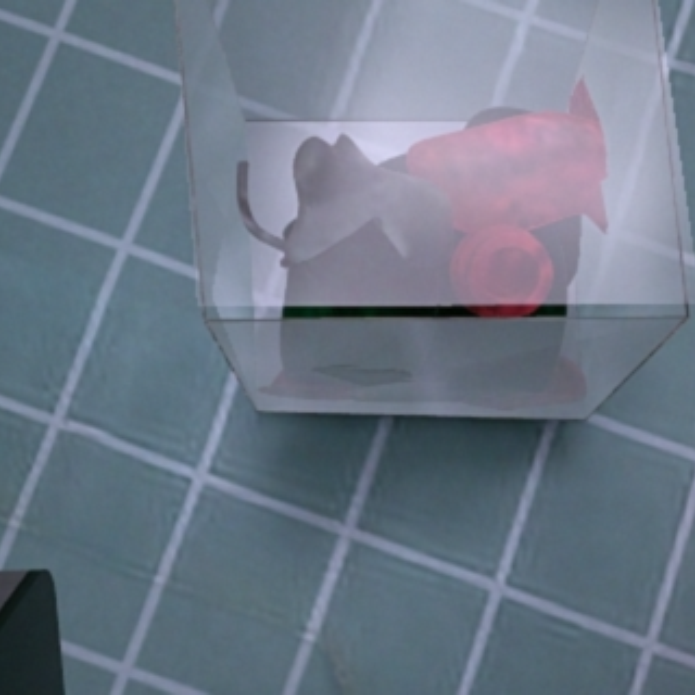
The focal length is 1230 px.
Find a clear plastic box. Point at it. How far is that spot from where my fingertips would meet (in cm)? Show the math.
Where the fingertips would meet: pixel (415, 614), depth ≈ 15.2 cm
Clear plastic box: pixel (552, 109), depth ≈ 20.0 cm
Forward = object depth − fingertip depth = 20.0 − 15.2 = 4.8 cm
Right of the fingertips ≈ 2.4 cm
Down from the fingertips ≈ -7.1 cm
Total distance = √(forward² + right² + down²) = √(4.8² + 2.4² + (-7.1)²) = 8.9 cm
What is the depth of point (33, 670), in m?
0.14
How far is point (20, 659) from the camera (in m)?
0.13
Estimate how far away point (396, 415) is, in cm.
30.3
